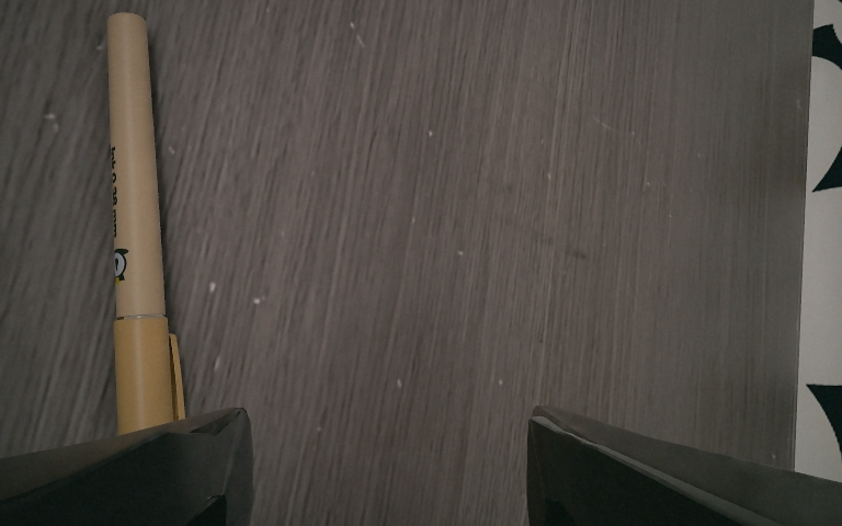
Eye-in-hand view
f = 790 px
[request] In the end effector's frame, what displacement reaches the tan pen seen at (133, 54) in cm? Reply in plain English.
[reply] Using the gripper's own axes, the move from the fingertips to the tan pen seen at (133, 54) is 7.0 centimeters to the left, 5.2 centimeters up and 11.2 centimeters forward.
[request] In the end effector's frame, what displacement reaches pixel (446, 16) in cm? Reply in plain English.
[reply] Using the gripper's own axes, the move from the fingertips to pixel (446, 16) is 1.4 centimeters to the right, 6.2 centimeters up and 20.7 centimeters forward.
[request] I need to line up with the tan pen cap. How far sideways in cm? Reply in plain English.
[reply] I need to move sideways to line up with the tan pen cap, and the move is 6.3 centimeters to the left.
